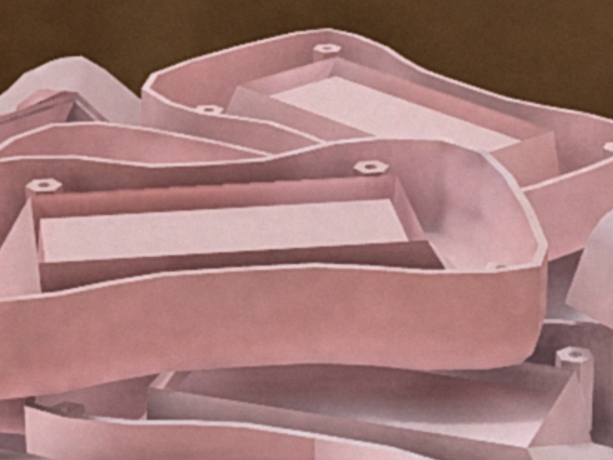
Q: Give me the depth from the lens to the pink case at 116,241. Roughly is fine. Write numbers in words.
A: thirty-seven centimetres
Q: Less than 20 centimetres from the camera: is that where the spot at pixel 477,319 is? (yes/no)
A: no
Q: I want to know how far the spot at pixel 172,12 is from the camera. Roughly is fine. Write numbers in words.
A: fifty-seven centimetres
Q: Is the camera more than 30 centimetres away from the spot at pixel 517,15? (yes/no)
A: yes
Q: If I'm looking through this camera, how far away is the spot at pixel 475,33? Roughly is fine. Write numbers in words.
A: fifty-one centimetres
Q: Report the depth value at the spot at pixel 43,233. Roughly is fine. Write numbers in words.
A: thirty-seven centimetres
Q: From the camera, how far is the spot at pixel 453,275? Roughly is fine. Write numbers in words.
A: thirty-five centimetres
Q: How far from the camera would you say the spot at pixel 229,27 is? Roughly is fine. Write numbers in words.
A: fifty-six centimetres
